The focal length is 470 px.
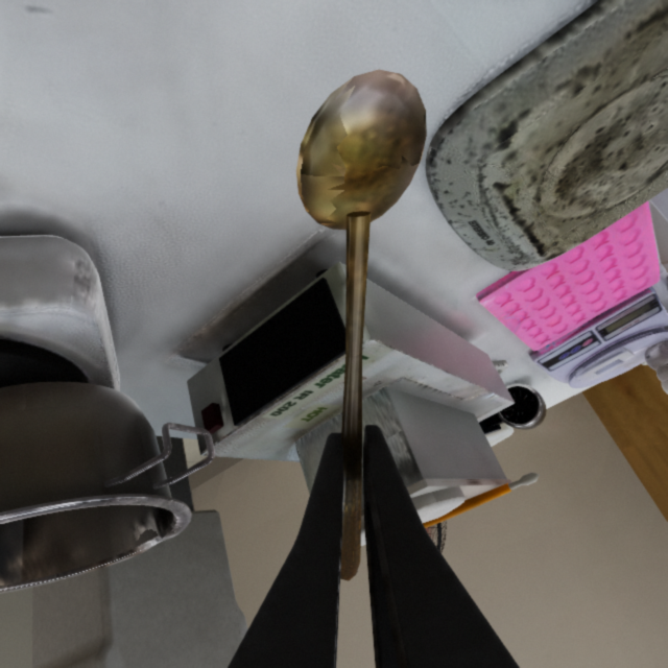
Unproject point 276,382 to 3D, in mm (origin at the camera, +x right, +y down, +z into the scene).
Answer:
(-34, 28, 275)

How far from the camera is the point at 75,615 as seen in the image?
0.480m

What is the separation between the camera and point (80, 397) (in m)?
0.212

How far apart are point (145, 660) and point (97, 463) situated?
37.9 cm

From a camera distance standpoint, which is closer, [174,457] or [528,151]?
[528,151]

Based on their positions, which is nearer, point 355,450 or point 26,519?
point 355,450

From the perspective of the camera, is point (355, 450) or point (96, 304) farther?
point (96, 304)

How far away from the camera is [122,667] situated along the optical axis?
437 mm

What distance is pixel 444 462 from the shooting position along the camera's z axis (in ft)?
1.022

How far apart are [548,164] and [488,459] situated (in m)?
0.235

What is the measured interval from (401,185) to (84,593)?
565mm

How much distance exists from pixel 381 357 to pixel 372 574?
17.1 centimetres

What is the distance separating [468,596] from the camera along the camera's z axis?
0.071 m

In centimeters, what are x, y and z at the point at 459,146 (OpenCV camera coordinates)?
(6.5, -9.6, 24.2)

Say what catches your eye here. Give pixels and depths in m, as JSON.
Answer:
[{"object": "steel pot", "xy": [70, 479], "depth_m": 0.184}, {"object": "lilac kitchen scale", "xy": [615, 328], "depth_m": 0.546}, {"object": "gold spoon", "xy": [374, 168], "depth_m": 0.067}]

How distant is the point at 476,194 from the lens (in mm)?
270

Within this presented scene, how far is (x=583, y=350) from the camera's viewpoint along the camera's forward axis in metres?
0.571

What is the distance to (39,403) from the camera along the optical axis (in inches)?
7.87
